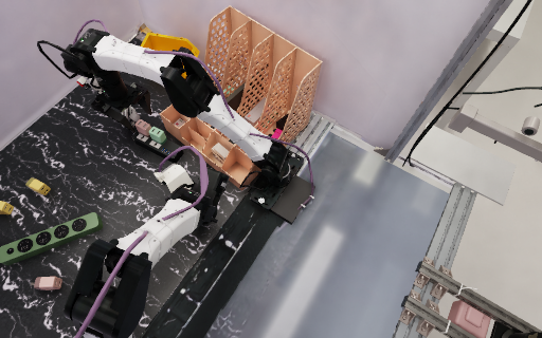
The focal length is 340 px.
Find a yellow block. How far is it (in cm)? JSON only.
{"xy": [39, 186], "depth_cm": 93.0}
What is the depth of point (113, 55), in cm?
71.6
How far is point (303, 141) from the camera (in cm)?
109.0
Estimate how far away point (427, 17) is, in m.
0.691
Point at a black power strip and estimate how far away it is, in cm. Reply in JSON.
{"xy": [154, 147], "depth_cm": 101.5}
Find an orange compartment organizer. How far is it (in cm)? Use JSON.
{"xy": [300, 76], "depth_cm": 97.3}
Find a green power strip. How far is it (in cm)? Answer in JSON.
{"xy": [42, 244], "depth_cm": 86.6}
